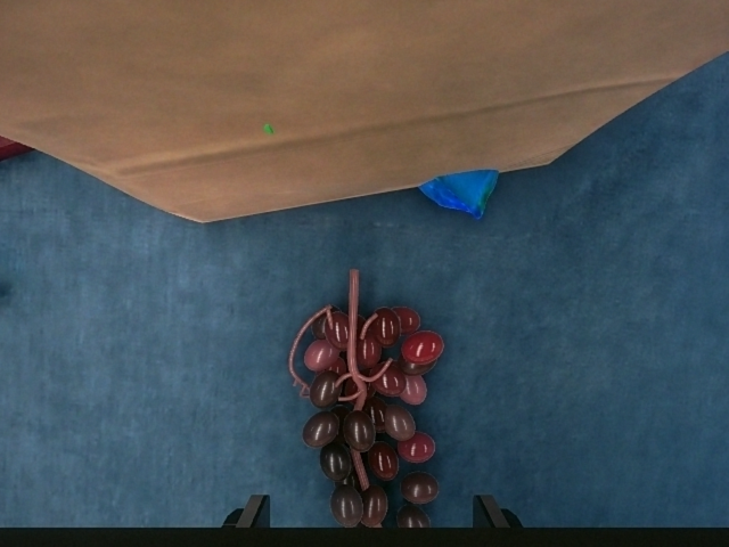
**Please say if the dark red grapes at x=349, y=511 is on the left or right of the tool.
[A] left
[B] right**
[A]

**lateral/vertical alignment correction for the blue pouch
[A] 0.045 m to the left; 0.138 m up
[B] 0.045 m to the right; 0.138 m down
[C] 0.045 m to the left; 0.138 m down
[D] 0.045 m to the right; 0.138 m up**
[D]

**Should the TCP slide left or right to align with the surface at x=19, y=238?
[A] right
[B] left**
[B]

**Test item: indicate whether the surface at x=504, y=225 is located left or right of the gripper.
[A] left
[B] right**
[B]

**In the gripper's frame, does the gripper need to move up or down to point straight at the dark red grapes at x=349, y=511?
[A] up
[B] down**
[B]

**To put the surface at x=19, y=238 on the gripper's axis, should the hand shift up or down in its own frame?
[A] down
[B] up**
[B]

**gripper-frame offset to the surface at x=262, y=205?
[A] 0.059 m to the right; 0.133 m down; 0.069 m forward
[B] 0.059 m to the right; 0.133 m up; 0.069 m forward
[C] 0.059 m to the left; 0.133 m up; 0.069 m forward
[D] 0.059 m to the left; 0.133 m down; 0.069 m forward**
[C]

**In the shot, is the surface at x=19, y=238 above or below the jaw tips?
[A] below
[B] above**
[B]

